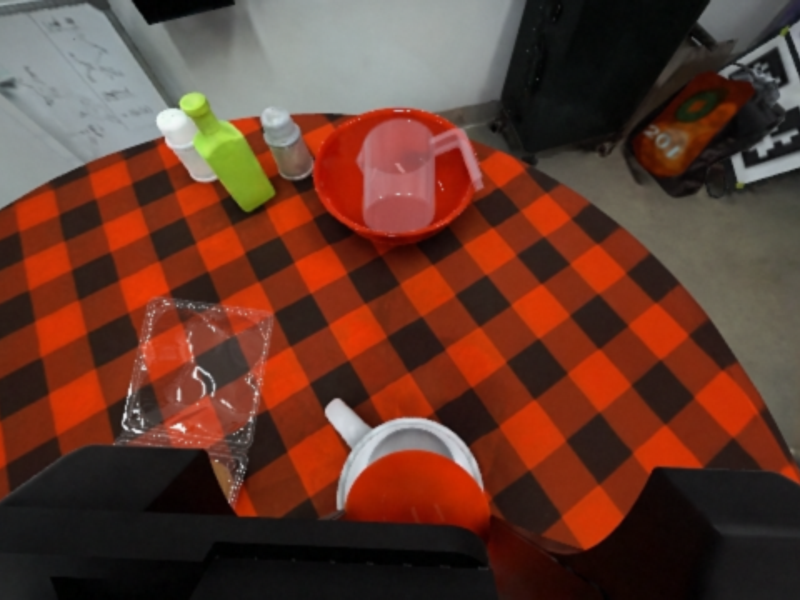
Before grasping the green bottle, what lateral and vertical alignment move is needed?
17.4 cm left, then 17.7 cm up
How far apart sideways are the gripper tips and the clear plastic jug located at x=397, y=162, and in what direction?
2.1 cm left
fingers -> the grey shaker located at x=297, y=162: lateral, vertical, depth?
13.9 cm left, then 17.0 cm up, then 29.3 cm forward
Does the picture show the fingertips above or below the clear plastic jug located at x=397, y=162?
below
